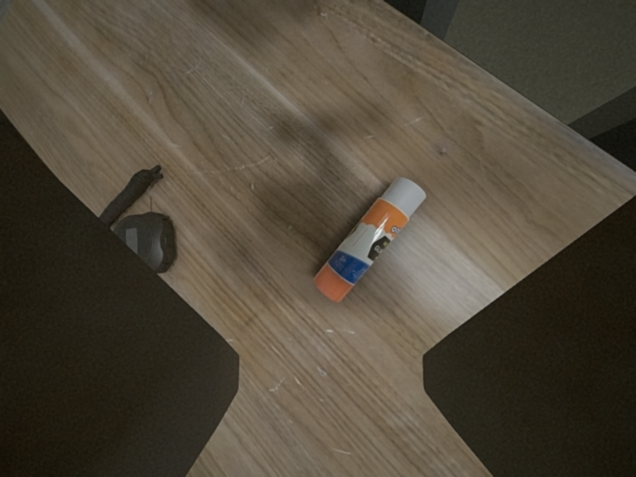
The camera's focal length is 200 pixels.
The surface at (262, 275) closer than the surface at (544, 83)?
yes

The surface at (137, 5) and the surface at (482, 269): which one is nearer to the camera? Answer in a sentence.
From the camera's viewpoint, the closer of the surface at (137, 5) and the surface at (482, 269) is the surface at (482, 269).

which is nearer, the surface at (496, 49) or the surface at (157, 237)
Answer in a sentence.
Of the surface at (496, 49) and the surface at (157, 237), nearest the camera position is the surface at (157, 237).

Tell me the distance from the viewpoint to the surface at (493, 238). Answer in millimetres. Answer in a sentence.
The distance from the camera to the surface at (493, 238) comes out to 140 mm.

